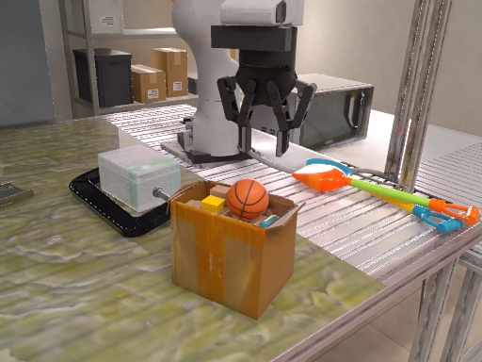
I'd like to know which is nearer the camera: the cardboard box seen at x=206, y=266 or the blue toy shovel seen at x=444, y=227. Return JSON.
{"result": "cardboard box"}
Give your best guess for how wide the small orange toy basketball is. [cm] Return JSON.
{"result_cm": 5.9}
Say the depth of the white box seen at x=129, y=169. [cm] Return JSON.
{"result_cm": 85.9}
